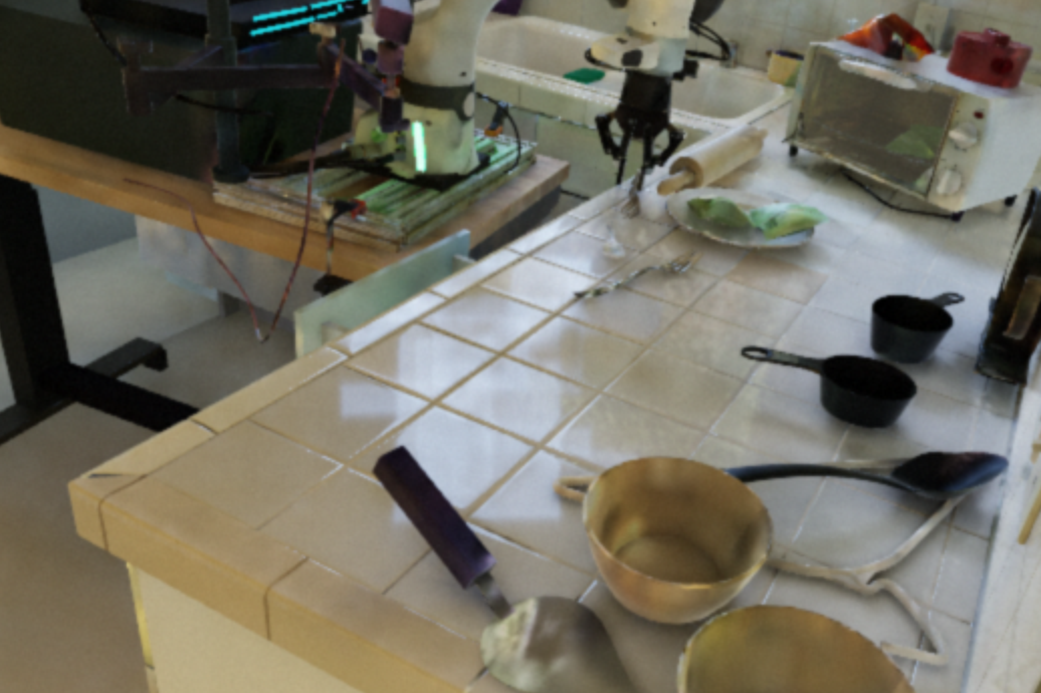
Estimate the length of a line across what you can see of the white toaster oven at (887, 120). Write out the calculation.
Real size: about 42.1 cm
Opposite edges: (794, 92), (1034, 165)
Size in pixels = sqrt((1034 - 794)^2 + (165 - 92)^2) = 251 px
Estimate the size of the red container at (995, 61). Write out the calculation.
Real size: about 11.8 cm
Opposite edges: (952, 45), (1024, 69)
Size in pixels = sqrt((1024 - 952)^2 + (69 - 45)^2) = 76 px
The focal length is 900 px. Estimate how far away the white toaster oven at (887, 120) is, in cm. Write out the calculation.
Distance = focal length * real size / size in pixels = 900 * 42.1 / 251 = 151.0 cm
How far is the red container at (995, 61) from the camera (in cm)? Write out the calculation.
Distance = focal length * real size / size in pixels = 900 * 11.8 / 76 = 139.7 cm
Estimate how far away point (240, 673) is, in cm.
71.2
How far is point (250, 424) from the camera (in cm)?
74.6
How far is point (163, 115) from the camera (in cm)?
137.7
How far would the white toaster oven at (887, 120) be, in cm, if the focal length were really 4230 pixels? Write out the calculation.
Distance = focal length * real size / size in pixels = 4230 * 42.1 / 251 = 709.5 cm
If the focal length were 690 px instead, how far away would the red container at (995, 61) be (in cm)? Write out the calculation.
Distance = focal length * real size / size in pixels = 690 * 11.8 / 76 = 107.1 cm
